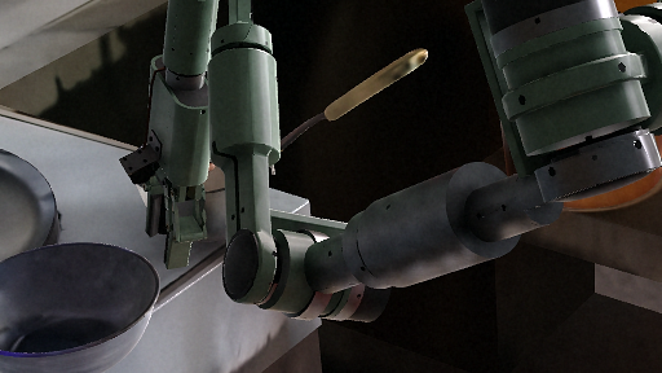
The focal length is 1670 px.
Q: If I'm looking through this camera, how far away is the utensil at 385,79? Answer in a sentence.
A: The camera's distance to the utensil at 385,79 comes out to 1.88 meters.
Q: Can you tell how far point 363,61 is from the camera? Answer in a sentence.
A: Point 363,61 is at a depth of 2.75 meters.
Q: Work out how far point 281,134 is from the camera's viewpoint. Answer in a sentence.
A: From where the picture was taken, point 281,134 is about 2.86 meters away.
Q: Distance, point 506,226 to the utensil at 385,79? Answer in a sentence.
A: As the crow flies, point 506,226 to the utensil at 385,79 is 0.70 meters.
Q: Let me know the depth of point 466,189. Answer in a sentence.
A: The camera is separated from point 466,189 by 1.24 meters.
